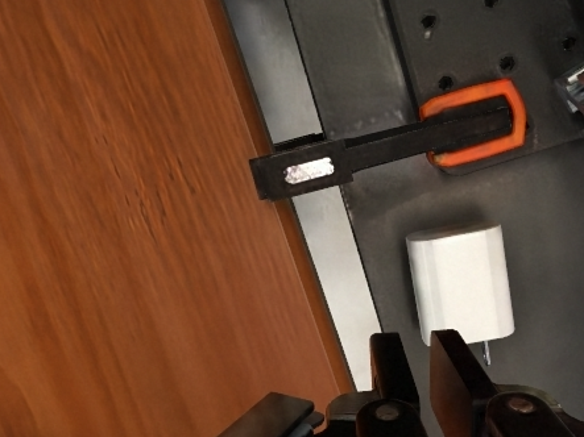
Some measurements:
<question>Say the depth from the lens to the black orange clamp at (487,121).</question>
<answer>Close to 0.244 m.</answer>
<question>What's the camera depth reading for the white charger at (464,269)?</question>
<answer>Around 0.260 m.</answer>
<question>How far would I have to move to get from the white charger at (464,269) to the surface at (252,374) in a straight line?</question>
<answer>Around 0.101 m.</answer>
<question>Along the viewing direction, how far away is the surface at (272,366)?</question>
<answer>I'd say 0.274 m.</answer>
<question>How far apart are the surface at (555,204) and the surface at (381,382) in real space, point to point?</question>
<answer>I get 0.177 m.</answer>
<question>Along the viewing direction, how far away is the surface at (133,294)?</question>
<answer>About 0.272 m.</answer>
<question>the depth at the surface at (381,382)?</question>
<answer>It's about 0.137 m away.</answer>
